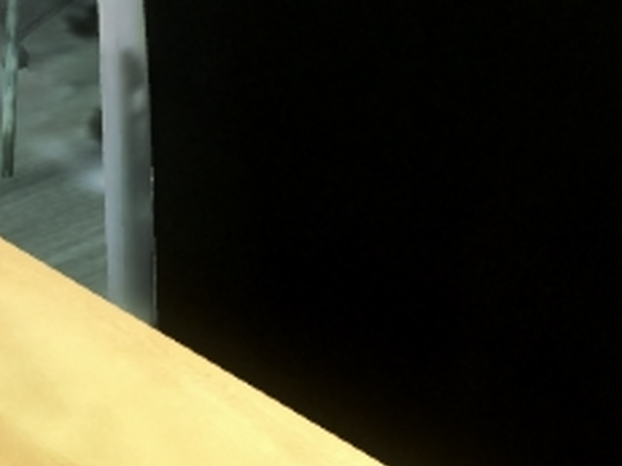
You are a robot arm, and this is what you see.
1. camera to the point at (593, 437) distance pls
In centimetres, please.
Roughly 78.3cm
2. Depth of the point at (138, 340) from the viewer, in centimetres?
Roughly 54.0cm
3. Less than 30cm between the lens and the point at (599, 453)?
No
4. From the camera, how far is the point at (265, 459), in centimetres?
Roughly 47.9cm
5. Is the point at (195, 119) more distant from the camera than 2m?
No
